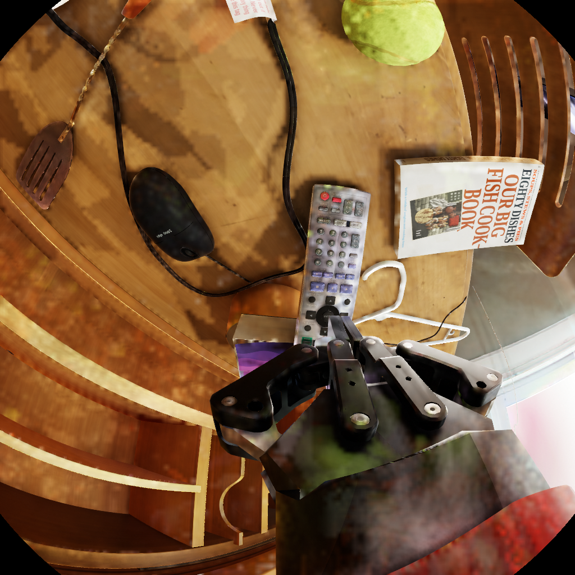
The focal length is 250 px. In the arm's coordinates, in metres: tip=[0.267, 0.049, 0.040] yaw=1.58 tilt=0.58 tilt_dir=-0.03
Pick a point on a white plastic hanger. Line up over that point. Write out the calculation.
White plastic hanger: at (386, 314)
Going straight down, the gripper lands at: (329, 264)
Error right in the picture ~ 0.107 m
Error up in the picture ~ -0.138 m
Picture right, in the arm's axes = (cos(yaw), sin(yaw)) = (cos(1.58), sin(1.58)) = (-0.009, 1.000)
Picture up, in the arm's axes = (-sin(yaw), cos(yaw)) = (-1.000, -0.009)
Move = error right * picture right + error up * picture up = 0.107 * (-0.009, 1.000) + (-0.138) * (-1.000, -0.009) = (0.137, 0.108) m
New position = tip + move = (0.267, 0.049) + (0.137, 0.108) = (0.404, 0.157) m
Length of the move = sqrt(0.137**2 + 0.108**2) = 0.174 m
Already lined up (within 0.02 m)? 0.174 >= 0.02, so no
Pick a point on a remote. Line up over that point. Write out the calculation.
Remote: at (347, 218)
Going straight down, the gripper lands at: (329, 264)
Error right in the picture ~ 0.014 m
Error up in the picture ~ 0.031 m
Picture right, in the arm's axes = (cos(yaw), sin(yaw)) = (cos(1.58), sin(1.58)) = (-0.009, 1.000)
Picture up, in the arm's axes = (-sin(yaw), cos(yaw)) = (-1.000, -0.009)
Move = error right * picture right + error up * picture up = 0.014 * (-0.009, 1.000) + 0.031 * (-1.000, -0.009) = (-0.031, 0.014) m
New position = tip + move = (0.267, 0.049) + (-0.031, 0.014) = (0.236, 0.063) m
Length of the move = sqrt((-0.031)**2 + 0.014**2) = 0.034 m
Already lined up (within 0.02 m)? 0.034 >= 0.02, so no
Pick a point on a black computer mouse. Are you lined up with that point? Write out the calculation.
Black computer mouse: at (149, 191)
Going straight down, the gripper lands at: (329, 264)
Error right in the picture ~ -0.153 m
Error up in the picture ~ 0.062 m
Picture right, in the arm's axes = (cos(yaw), sin(yaw)) = (cos(1.58), sin(1.58)) = (-0.009, 1.000)
Picture up, in the arm's axes = (-sin(yaw), cos(yaw)) = (-1.000, -0.009)
Move = error right * picture right + error up * picture up = -0.153 * (-0.009, 1.000) + 0.062 * (-1.000, -0.009) = (-0.061, -0.154) m
New position = tip + move = (0.267, 0.049) + (-0.061, -0.154) = (0.206, -0.105) m
Length of the move = sqrt((-0.061)**2 + (-0.154)**2) = 0.166 m
Lined up (within 0.02 m)? 0.166 >= 0.02, so no
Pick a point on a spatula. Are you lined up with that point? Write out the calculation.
Spatula: at (51, 136)
Going straight down, the gripper lands at: (329, 264)
Error right in the picture ~ -0.264 m
Error up in the picture ~ 0.139 m
Picture right, in the arm's axes = (cos(yaw), sin(yaw)) = (cos(1.58), sin(1.58)) = (-0.009, 1.000)
Picture up, in the arm's axes = (-sin(yaw), cos(yaw)) = (-1.000, -0.009)
Move = error right * picture right + error up * picture up = -0.264 * (-0.009, 1.000) + 0.139 * (-1.000, -0.009) = (-0.137, -0.265) m
New position = tip + move = (0.267, 0.049) + (-0.137, -0.265) = (0.130, -0.216) m
Length of the move = sqrt((-0.137)**2 + (-0.265)**2) = 0.298 m
Lined up (within 0.02 m)? 0.298 >= 0.02, so no
